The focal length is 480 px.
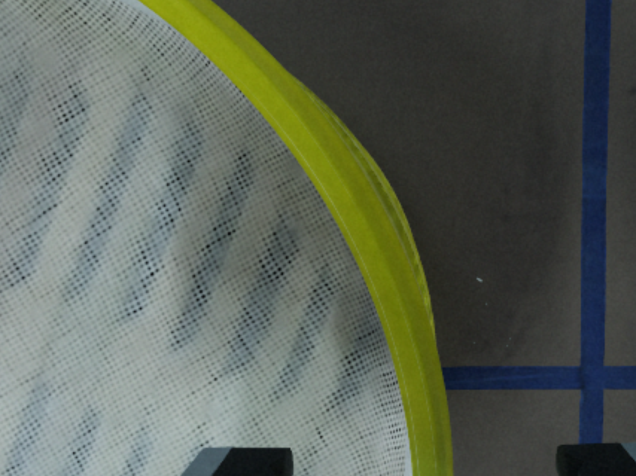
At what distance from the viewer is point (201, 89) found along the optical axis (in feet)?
0.381

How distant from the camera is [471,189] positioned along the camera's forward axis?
0.616 feet

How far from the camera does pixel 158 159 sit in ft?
0.398

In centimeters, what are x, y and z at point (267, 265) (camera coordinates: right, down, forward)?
(-0.9, 0.6, 11.9)

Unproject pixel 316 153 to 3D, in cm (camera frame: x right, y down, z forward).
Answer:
(0.1, -1.3, 7.3)

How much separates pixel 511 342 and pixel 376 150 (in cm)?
9.9

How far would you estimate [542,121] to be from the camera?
17.8cm

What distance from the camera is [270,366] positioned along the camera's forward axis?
0.398 feet

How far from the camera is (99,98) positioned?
0.401ft

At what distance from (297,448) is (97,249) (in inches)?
2.69

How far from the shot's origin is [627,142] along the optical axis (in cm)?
17.2

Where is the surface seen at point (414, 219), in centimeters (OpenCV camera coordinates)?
(4.4, -0.9, 19.4)

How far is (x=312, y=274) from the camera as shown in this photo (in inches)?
4.61

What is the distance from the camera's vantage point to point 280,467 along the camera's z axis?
0.264 feet
